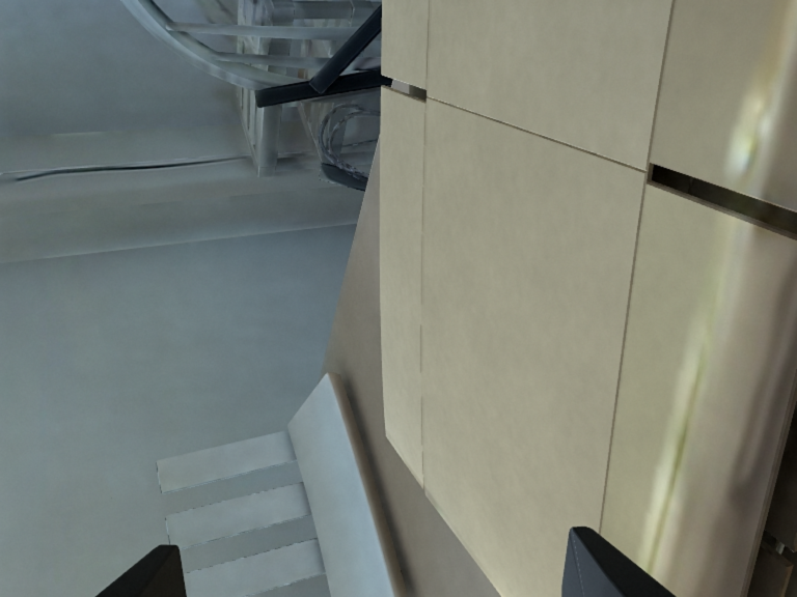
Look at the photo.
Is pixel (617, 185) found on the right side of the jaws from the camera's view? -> yes
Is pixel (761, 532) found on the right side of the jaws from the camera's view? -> yes
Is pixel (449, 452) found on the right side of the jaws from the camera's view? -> yes
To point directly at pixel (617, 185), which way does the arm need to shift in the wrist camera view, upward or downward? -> up
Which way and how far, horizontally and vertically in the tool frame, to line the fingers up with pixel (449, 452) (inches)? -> 1.3 inches right / 4.9 inches down
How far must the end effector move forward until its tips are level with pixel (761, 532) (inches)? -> approximately 2.1 inches
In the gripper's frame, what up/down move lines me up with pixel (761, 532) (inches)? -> 1.7 inches down
